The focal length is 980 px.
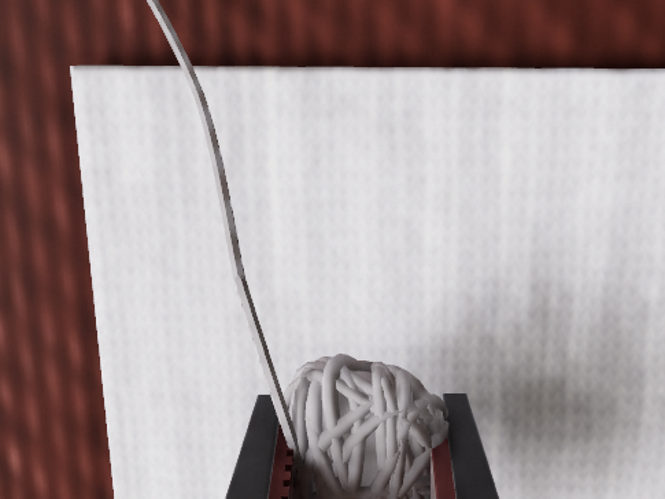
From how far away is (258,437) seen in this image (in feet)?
0.548

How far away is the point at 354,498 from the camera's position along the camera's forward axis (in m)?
0.164

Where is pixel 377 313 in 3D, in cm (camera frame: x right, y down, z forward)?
(0.9, 1.3, 19.9)

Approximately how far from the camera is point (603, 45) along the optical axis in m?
0.181

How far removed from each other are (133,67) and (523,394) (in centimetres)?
10.2

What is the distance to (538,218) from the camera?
188 millimetres

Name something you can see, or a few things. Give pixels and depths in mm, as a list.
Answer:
- white yarn strand (214, 154): 169 mm

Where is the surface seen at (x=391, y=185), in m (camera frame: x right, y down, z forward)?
(0.012, -0.013, 0.190)

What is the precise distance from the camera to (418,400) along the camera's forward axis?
16.5 cm

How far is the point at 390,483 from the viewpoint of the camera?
0.164 metres

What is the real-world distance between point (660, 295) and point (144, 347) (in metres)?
0.107

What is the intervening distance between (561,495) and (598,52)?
0.094 m

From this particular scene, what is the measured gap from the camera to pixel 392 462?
163 mm

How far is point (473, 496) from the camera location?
0.151 meters

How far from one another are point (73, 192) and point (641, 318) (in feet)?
0.390
